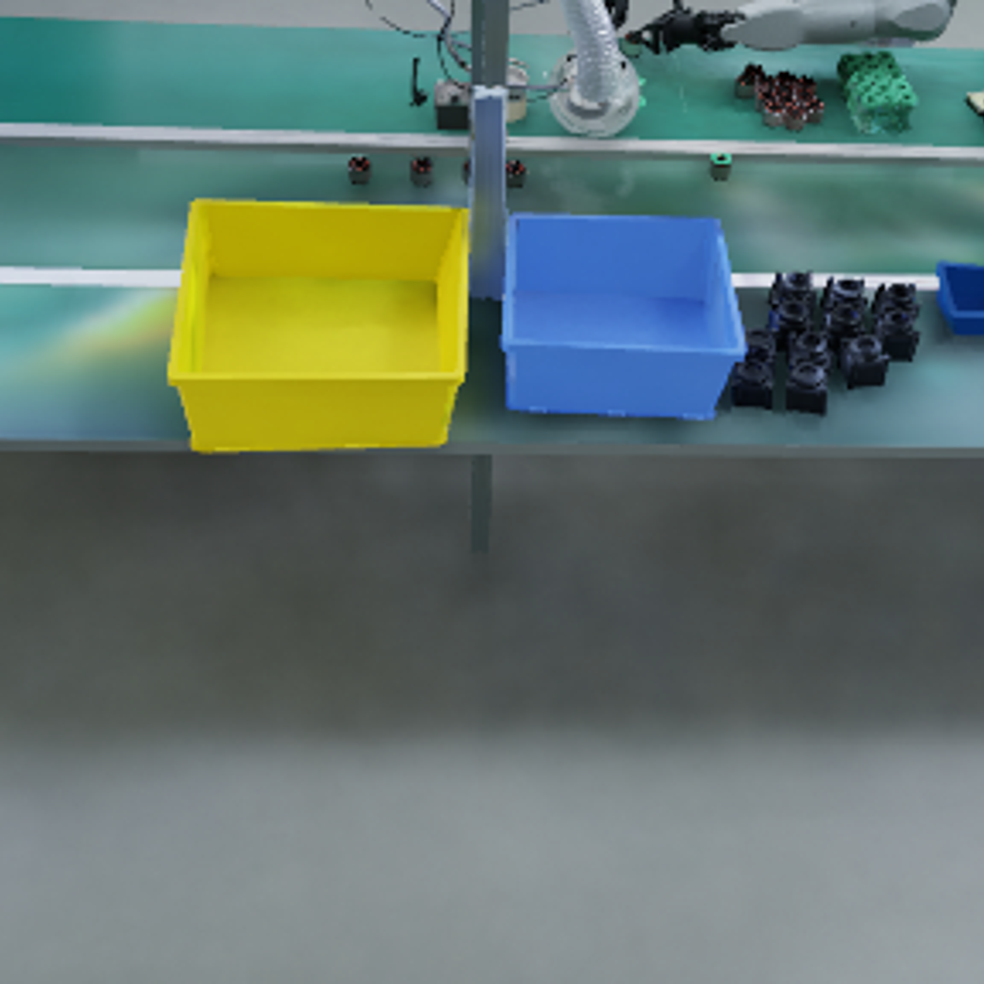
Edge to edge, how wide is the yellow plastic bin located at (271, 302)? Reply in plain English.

Somewhere near 0.45 meters.

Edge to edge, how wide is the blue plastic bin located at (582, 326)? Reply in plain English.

Somewhere near 0.40 meters.

